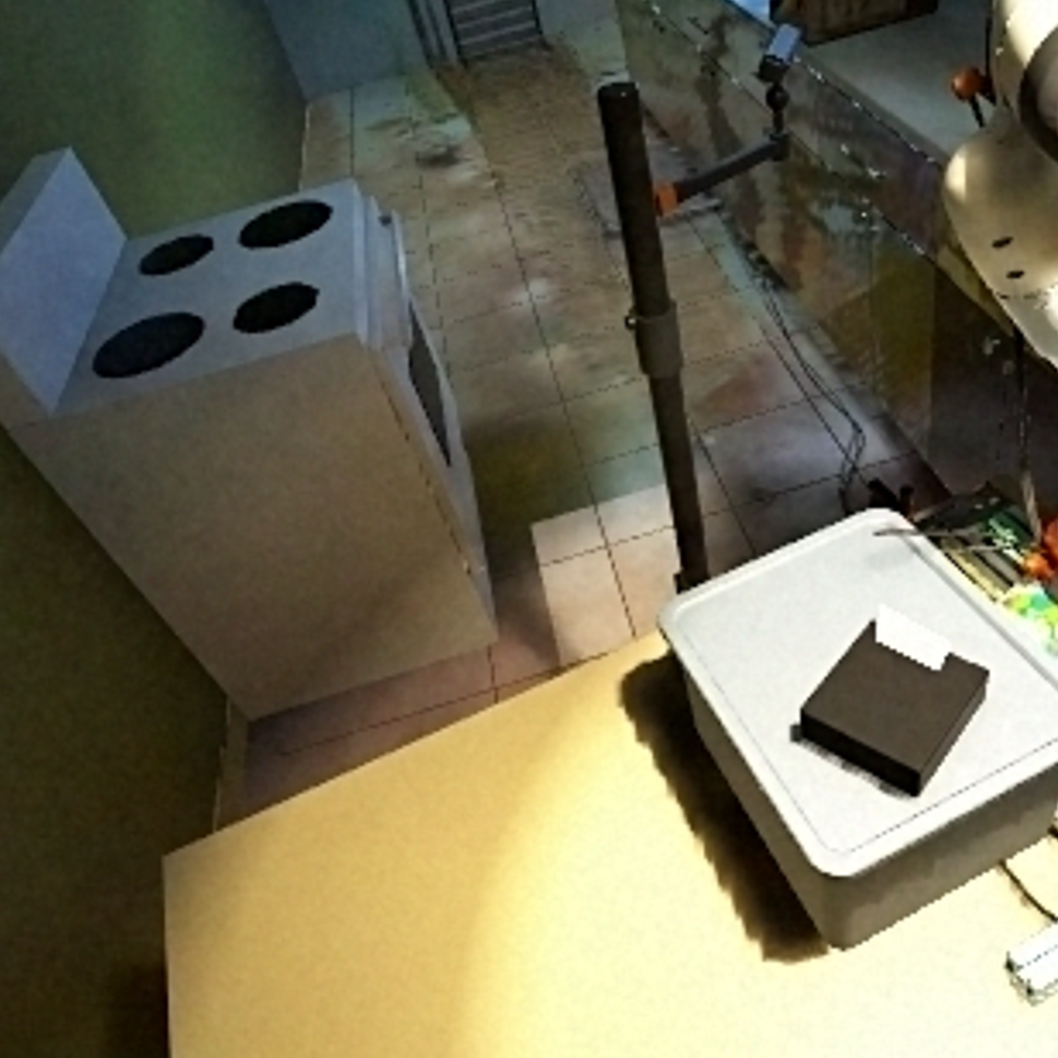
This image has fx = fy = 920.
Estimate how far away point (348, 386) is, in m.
1.728
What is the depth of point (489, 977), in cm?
91.0
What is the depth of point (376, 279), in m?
1.906
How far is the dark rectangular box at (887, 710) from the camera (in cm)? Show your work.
Actual size: about 14.2 cm
Opposite edges: (852, 763), (937, 636)
Apparent size = sqrt((937 - 852)^2 + (763 - 636)^2) = 153 px
Depth = focal length * actual size / apparent size = 920 * 14.2 / 153 = 85.4 cm
